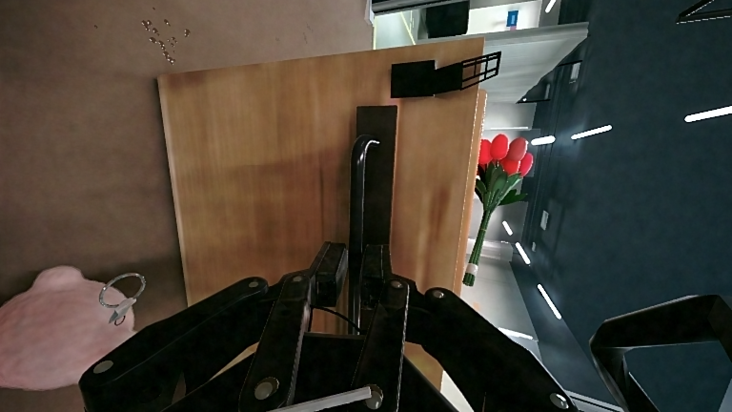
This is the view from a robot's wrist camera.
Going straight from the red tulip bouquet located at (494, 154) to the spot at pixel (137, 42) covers 551 millimetres.
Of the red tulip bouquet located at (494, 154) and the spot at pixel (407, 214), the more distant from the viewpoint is the red tulip bouquet located at (494, 154).
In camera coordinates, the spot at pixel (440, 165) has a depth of 163 millimetres.
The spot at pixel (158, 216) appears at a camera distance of 275 millimetres.
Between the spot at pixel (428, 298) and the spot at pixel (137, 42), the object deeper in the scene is the spot at pixel (137, 42).
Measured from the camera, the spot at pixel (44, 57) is 190 millimetres away.
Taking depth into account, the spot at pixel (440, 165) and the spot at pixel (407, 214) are 42 millimetres apart.
